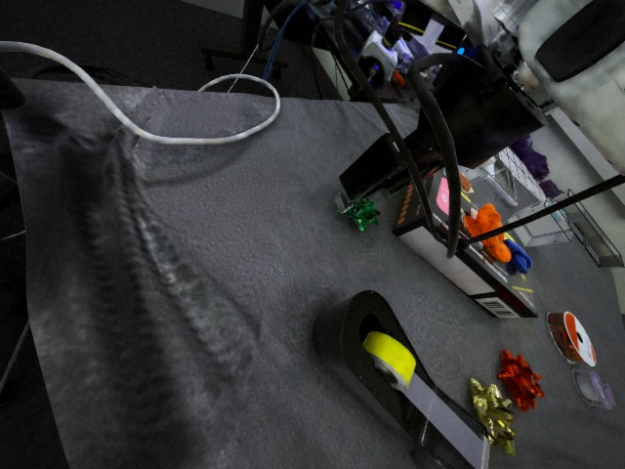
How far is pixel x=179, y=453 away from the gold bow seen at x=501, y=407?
351 mm
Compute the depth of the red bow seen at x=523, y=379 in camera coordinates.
271 mm
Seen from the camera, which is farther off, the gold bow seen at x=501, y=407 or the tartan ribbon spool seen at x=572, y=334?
the tartan ribbon spool
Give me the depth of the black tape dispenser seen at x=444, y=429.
147 mm
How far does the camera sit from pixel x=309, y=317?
194 mm
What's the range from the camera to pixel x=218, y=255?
179 mm
